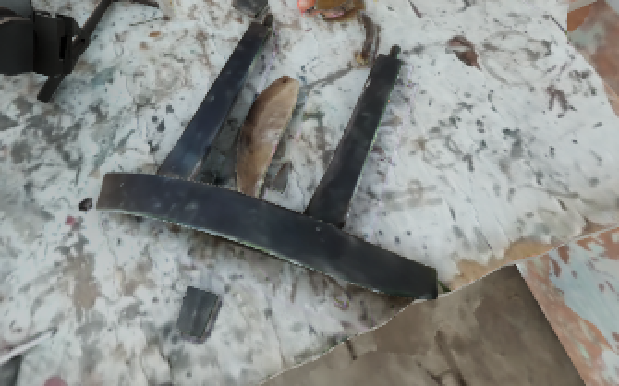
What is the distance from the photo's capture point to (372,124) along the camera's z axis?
586 mm

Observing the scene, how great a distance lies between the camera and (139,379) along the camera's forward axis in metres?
0.49

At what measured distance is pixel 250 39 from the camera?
0.64 meters

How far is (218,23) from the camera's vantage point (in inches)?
27.00

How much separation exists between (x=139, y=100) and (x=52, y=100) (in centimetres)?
11.1

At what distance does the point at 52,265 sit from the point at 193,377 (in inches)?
7.93

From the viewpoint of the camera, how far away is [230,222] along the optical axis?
492mm

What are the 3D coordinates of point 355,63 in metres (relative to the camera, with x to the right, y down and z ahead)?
(0.061, -0.175, 0.664)

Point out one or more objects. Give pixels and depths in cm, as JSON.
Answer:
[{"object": "tan scrap", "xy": [250, 167], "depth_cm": 58.4}]

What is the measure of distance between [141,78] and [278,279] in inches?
12.81

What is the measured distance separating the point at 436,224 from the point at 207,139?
281mm

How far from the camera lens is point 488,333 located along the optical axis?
1.33 meters

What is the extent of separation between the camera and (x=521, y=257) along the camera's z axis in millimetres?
561

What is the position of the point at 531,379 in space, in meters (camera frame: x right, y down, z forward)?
(0.562, 0.472, 1.296)

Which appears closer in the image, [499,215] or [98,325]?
[98,325]

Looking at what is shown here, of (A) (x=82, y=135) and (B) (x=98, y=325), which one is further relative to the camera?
(A) (x=82, y=135)

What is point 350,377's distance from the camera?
4.190 feet
